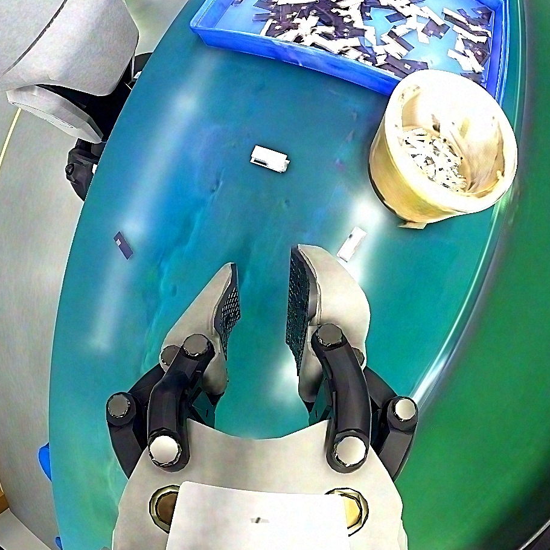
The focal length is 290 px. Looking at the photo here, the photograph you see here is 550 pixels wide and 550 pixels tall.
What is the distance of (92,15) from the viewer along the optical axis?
21.4 cm

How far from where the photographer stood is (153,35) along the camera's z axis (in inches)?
42.71

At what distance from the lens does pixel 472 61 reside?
0.21m

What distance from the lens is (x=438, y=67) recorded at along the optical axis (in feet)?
0.74

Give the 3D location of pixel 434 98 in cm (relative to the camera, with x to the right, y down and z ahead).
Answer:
(12.8, -13.8, 17.8)

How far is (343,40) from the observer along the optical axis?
0.778 ft

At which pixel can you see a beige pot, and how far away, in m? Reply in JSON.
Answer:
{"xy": [392, 179], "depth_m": 0.198}

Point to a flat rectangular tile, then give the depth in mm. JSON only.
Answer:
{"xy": [354, 244], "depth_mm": 265}

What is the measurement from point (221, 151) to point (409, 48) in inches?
9.44

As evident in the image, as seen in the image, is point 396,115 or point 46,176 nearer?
point 396,115

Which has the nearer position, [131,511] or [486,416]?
[131,511]

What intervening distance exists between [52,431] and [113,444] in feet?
1.71

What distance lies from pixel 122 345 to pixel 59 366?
150 mm

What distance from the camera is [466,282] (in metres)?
0.25

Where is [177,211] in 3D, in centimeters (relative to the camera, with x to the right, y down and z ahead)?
(-10.3, -6.7, 29.2)

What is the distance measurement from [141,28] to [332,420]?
1.89 metres

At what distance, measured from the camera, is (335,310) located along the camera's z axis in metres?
0.09

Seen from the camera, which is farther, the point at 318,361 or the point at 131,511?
the point at 318,361

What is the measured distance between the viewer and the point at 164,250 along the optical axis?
0.30 metres

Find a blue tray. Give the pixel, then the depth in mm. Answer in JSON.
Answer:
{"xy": [214, 17], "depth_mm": 249}
